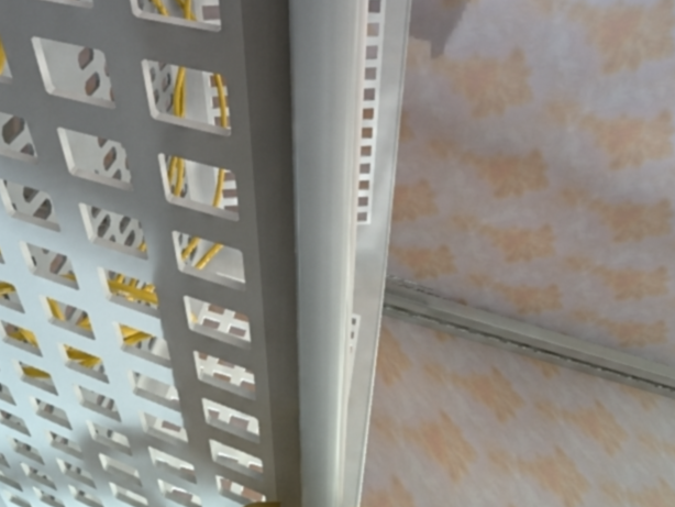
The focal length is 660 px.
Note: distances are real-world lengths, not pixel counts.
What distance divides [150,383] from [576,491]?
51.9 cm

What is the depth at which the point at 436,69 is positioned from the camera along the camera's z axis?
0.482 meters

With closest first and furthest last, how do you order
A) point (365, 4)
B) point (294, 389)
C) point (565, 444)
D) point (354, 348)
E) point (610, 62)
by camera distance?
point (365, 4), point (294, 389), point (354, 348), point (610, 62), point (565, 444)

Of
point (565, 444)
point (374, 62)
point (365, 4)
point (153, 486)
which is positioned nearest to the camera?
point (365, 4)

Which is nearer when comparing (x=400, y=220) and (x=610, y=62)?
(x=610, y=62)

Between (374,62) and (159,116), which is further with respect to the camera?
(374,62)

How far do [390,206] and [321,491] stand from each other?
0.293 m

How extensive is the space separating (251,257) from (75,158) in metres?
0.160

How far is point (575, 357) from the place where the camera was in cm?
73.9

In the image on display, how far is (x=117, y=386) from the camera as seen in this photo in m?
0.106

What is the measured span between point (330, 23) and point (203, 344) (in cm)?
5.5

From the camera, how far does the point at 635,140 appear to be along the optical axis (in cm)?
50.8

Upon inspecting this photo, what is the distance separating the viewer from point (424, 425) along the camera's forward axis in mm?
647

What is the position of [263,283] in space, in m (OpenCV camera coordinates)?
(-0.009, 0.003, 0.077)

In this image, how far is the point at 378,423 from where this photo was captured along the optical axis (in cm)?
63.0

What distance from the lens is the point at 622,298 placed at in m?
0.670

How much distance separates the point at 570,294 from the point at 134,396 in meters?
0.632

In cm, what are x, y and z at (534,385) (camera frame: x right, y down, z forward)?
(21.7, 14.6, 73.0)

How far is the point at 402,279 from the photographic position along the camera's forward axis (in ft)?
2.299

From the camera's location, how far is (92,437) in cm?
12.3

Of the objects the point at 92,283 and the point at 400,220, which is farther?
the point at 400,220

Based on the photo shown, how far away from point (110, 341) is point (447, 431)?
59.4cm

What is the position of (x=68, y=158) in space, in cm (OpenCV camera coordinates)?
(-3.2, -1.1, 7.8)
